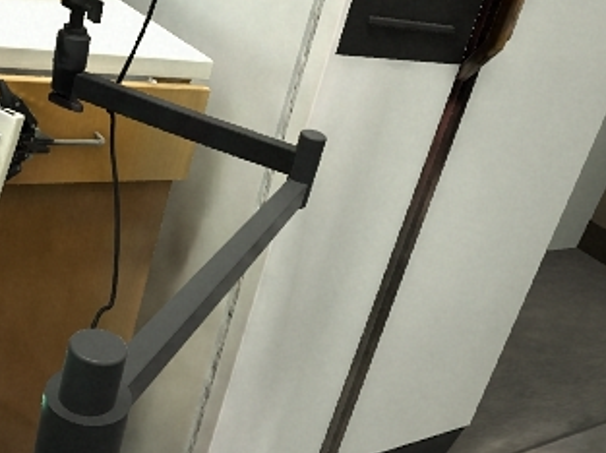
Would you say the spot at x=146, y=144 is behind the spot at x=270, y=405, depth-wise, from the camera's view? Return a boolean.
False
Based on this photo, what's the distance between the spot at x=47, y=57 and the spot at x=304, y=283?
I'd say 0.5 metres.
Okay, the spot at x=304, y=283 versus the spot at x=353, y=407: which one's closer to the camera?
The spot at x=304, y=283 is the nearer one.
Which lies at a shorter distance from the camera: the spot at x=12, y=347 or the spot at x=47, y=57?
The spot at x=47, y=57.
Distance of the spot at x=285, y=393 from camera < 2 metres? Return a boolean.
True
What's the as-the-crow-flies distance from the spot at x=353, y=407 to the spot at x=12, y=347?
I get 0.6 metres.
